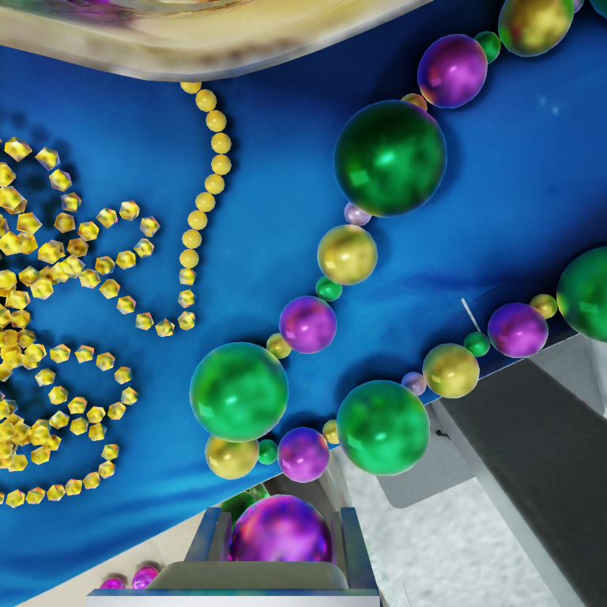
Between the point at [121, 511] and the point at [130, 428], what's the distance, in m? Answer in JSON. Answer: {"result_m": 0.06}
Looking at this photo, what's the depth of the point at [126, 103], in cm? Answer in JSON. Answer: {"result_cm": 22}
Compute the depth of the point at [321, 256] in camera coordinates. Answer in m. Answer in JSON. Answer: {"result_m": 0.22}
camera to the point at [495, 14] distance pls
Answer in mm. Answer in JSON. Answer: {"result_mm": 218}
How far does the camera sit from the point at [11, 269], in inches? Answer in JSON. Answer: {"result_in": 9}
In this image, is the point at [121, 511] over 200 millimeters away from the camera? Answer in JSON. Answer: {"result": true}
